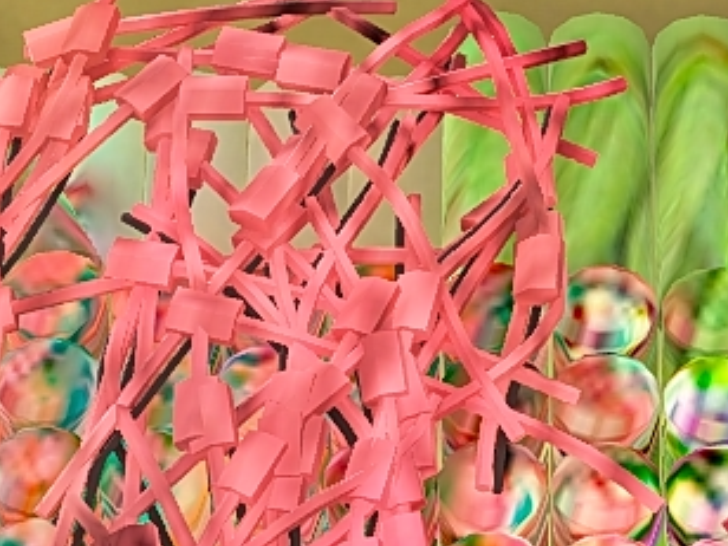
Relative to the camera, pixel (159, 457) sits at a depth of 66 cm.
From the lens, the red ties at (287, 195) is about 66 cm away.
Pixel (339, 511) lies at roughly 66 cm from the camera.
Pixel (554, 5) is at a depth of 73 cm.
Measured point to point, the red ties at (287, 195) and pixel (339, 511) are 4 cm apart.
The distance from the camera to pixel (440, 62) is 68 cm.
